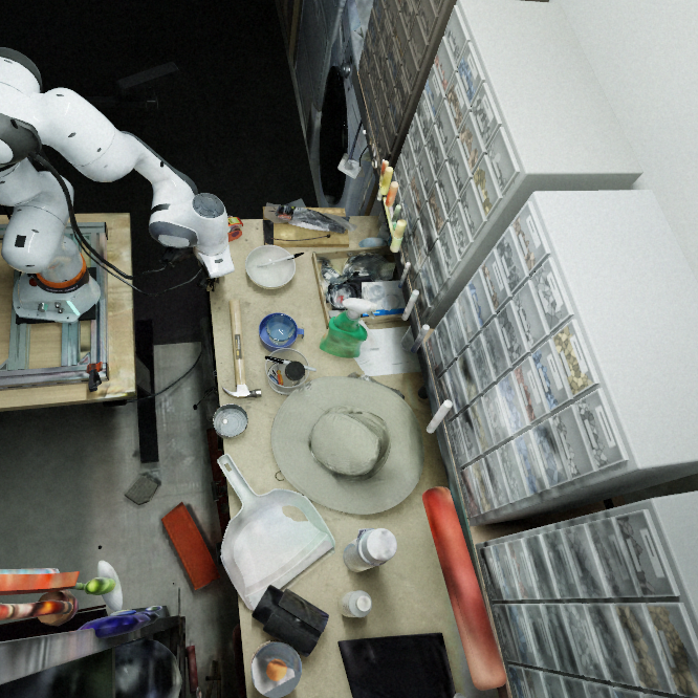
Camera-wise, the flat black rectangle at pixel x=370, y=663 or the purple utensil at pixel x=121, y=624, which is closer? The purple utensil.
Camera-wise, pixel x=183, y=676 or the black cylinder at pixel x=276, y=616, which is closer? The black cylinder at pixel x=276, y=616.
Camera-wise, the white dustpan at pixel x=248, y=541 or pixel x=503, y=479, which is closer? Pixel x=503, y=479.
